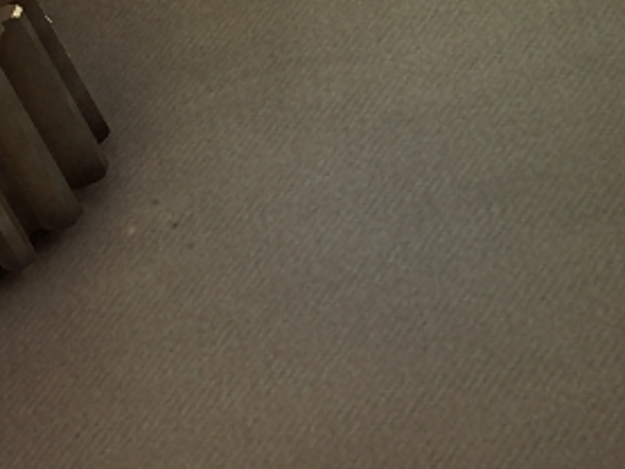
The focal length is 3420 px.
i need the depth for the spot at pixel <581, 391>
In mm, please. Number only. 346
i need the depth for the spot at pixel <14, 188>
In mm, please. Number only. 406
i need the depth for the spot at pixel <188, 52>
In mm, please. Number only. 428
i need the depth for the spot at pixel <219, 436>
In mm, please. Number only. 364
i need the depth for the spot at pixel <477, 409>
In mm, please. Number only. 350
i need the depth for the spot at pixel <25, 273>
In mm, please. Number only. 404
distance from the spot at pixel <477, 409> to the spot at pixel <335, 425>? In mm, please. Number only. 16
